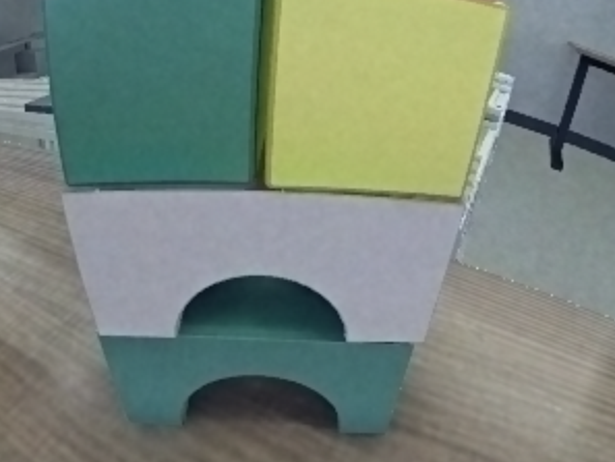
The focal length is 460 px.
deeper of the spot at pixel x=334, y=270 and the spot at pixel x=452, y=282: The spot at pixel x=452, y=282.
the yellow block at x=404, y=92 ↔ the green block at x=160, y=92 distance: 3.1 cm.
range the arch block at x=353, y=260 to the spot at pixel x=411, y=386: 5.6 cm.
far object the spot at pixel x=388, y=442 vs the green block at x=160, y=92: The spot at pixel x=388, y=442.
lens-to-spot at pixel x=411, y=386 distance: 11.1 cm.
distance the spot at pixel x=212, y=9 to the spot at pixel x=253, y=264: 3.8 cm.
